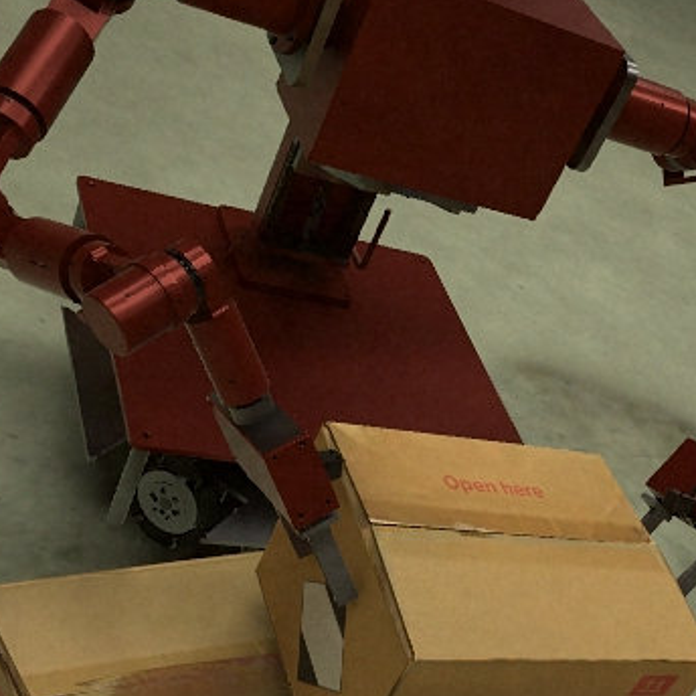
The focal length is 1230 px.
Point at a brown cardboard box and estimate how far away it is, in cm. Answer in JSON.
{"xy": [431, 674], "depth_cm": 104.0}
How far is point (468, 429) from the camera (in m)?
1.683
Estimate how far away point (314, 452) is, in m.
0.996
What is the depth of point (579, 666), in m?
1.113
